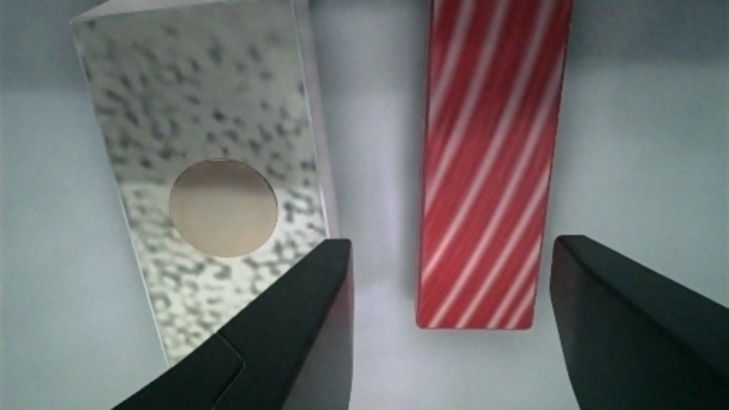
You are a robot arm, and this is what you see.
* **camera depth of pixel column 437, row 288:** 148 mm.
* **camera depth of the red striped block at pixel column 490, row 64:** 129 mm.
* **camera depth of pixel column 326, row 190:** 131 mm.
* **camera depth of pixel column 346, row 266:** 93 mm.
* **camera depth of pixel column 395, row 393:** 173 mm.
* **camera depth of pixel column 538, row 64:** 129 mm.
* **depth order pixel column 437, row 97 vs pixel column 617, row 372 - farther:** Pixel column 437, row 97.
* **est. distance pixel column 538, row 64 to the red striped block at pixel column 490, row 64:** 9 mm.
